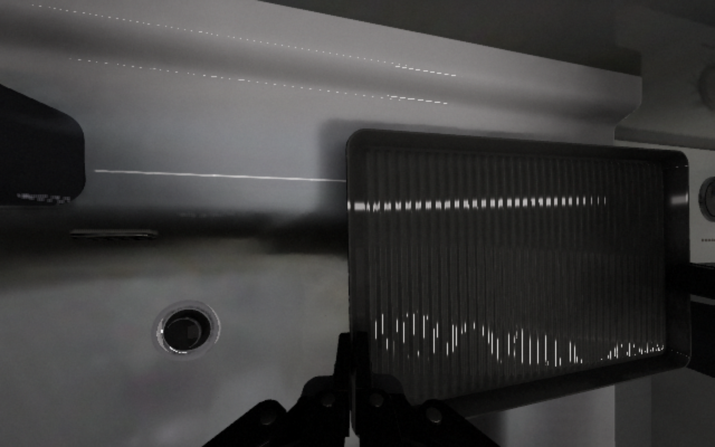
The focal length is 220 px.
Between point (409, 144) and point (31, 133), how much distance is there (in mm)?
170

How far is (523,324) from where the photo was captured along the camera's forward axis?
145 mm

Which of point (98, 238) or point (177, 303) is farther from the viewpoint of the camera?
point (177, 303)

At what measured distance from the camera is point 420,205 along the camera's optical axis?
0.13m

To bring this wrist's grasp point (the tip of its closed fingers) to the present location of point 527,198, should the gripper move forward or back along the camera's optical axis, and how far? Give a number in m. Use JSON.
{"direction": "forward", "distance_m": 0.025}

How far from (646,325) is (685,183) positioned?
11.4 cm

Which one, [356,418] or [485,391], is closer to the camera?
[356,418]

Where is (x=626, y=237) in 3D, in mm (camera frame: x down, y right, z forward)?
(11, 203, 164)

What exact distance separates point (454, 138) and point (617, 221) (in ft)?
0.50

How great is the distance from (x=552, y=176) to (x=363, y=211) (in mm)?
138

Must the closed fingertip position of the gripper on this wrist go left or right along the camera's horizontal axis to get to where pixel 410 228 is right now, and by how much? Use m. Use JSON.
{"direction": "right", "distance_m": 0.033}

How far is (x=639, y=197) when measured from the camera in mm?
167

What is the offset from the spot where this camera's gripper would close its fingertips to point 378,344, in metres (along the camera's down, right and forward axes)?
(0.001, 0.014, 0.005)

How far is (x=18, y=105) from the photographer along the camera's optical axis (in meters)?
0.09

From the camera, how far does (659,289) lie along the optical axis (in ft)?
0.57

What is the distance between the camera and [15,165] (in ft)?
0.28

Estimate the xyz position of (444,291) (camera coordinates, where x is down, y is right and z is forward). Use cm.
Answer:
(4.1, 5.3, 13.3)

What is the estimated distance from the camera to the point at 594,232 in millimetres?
158

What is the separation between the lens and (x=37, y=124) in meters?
0.09

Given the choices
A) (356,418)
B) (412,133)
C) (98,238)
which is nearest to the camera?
(356,418)

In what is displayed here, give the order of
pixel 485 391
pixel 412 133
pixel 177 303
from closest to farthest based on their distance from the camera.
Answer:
1. pixel 412 133
2. pixel 485 391
3. pixel 177 303

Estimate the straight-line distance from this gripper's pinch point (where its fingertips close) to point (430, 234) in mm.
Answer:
79

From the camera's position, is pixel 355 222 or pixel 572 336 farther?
pixel 572 336

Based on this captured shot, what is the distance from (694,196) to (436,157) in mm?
462

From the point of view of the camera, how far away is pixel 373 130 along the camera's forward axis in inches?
4.58

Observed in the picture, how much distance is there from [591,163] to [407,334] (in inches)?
7.13

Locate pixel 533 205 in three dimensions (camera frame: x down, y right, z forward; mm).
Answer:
(-13, 119, 147)
